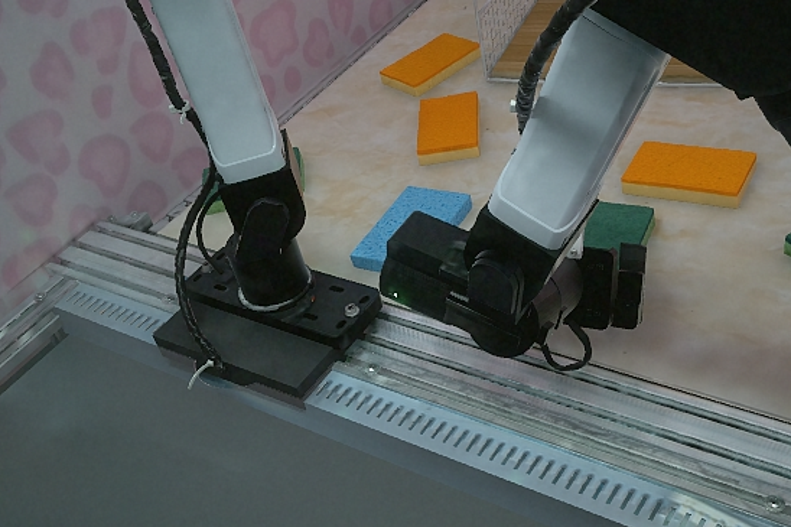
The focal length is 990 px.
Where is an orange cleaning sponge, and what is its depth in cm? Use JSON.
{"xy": [413, 80], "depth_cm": 119.3}
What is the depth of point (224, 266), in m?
0.968
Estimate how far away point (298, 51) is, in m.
1.328
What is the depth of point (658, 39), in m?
0.470
